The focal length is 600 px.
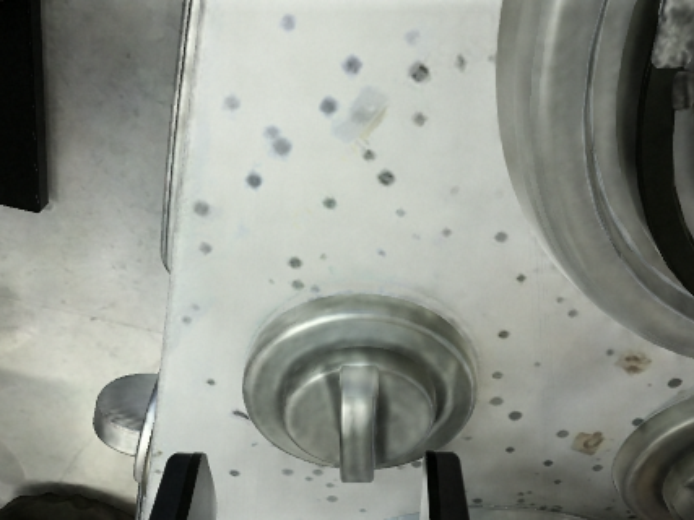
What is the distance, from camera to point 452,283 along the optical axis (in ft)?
0.403

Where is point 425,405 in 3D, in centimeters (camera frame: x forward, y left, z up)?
(12.7, -1.7, -3.1)

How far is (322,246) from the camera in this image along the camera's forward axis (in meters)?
0.119

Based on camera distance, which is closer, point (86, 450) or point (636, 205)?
point (636, 205)

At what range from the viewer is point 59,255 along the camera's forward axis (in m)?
0.829

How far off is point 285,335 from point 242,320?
1.2 centimetres

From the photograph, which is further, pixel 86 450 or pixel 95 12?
pixel 86 450

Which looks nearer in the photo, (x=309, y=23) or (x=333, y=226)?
(x=309, y=23)

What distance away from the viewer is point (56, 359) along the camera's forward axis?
0.943 metres

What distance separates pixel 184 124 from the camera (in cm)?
24.3

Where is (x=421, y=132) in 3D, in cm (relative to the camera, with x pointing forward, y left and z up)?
(10.5, -1.3, 2.2)

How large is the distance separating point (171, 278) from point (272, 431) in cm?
4.4

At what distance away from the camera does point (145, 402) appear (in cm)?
22.5

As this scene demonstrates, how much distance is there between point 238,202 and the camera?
4.50 inches

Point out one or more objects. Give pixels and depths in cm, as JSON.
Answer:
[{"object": "hob knob", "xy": [364, 400], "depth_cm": 11.8}, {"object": "oven knob", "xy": [112, 413], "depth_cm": 21.3}]

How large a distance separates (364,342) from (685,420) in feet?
0.256

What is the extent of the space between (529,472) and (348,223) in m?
0.089

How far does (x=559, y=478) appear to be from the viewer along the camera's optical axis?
0.158 meters
